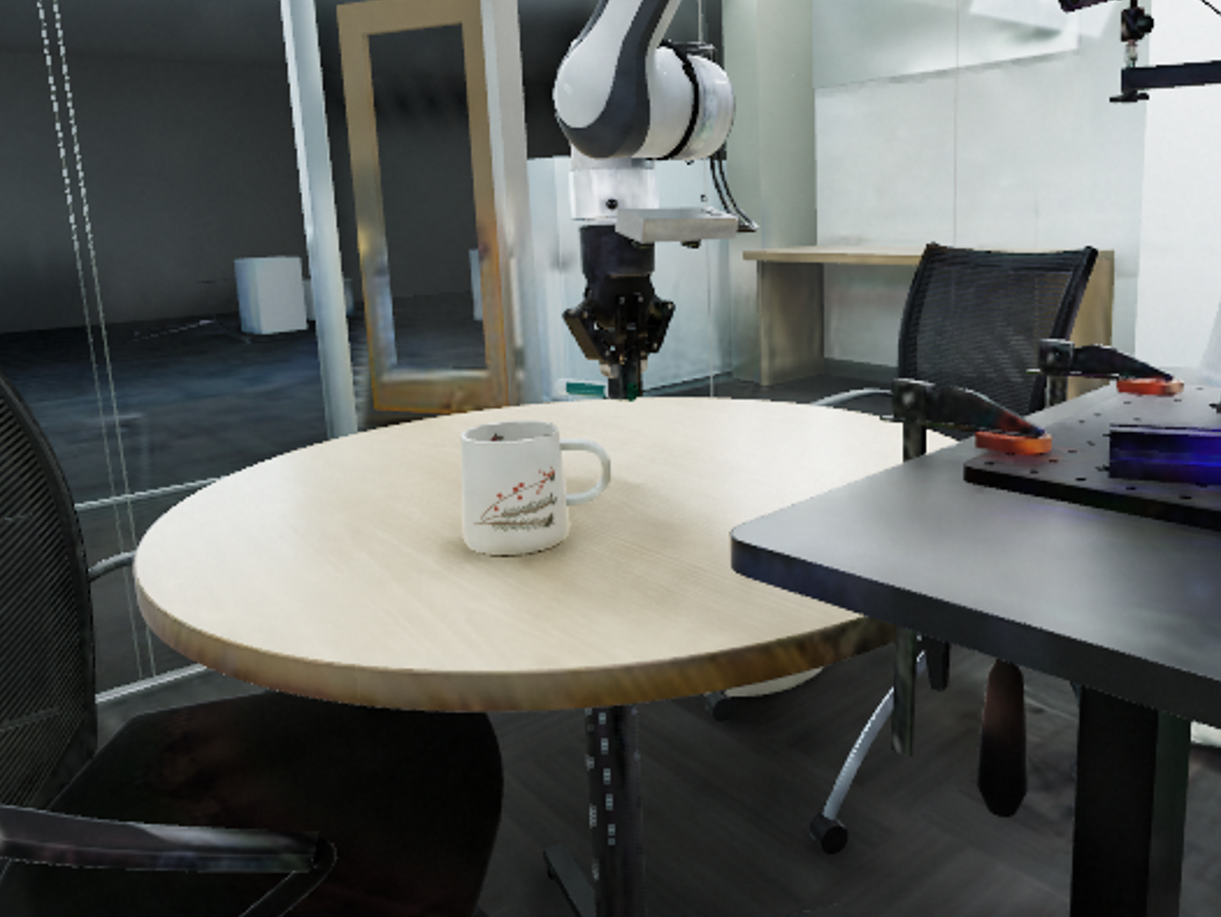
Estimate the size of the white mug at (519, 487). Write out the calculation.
Actual size ≈ 13.2 cm
Endpoints: (462, 489), (607, 486)
Apparent size = √((607 - 462)² + (489 - 486)²) = 145 px
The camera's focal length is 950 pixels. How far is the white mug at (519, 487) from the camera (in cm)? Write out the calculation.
Distance = focal length × actual size / apparent size = 950 × 13.2 / 145 = 86.5 cm
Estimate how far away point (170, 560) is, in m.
0.868
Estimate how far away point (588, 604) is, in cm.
74.1
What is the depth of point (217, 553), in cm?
88.3
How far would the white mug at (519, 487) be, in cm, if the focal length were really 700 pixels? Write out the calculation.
Distance = focal length × actual size / apparent size = 700 × 13.2 / 145 = 63.7 cm
